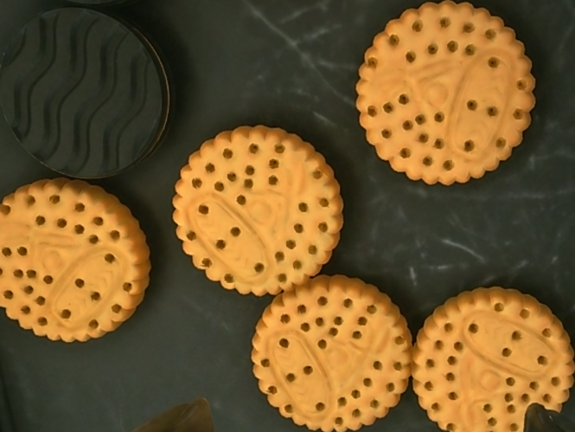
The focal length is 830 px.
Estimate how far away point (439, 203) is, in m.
0.244
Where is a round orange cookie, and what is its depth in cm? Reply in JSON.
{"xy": [48, 274], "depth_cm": 24.3}
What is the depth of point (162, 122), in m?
0.229
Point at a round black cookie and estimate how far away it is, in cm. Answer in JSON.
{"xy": [62, 83], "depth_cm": 22.6}
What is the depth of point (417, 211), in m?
0.245
